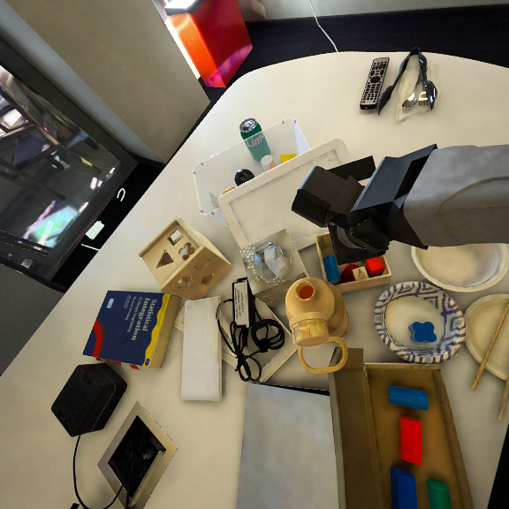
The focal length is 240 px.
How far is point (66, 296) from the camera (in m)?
0.82
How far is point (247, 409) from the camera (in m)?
0.49
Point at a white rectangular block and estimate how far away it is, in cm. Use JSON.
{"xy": [207, 337], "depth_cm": 56.7}
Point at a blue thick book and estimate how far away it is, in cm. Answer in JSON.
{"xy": [126, 329], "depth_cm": 63.2}
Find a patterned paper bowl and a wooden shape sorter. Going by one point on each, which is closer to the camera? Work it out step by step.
Patterned paper bowl: at (420, 302), depth ≈ 48.6 cm
Wooden shape sorter: at (193, 269), depth ≈ 55.5 cm
Depths: 48.6 < 55.5
Closer to the camera: patterned paper bowl
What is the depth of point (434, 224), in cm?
17.4
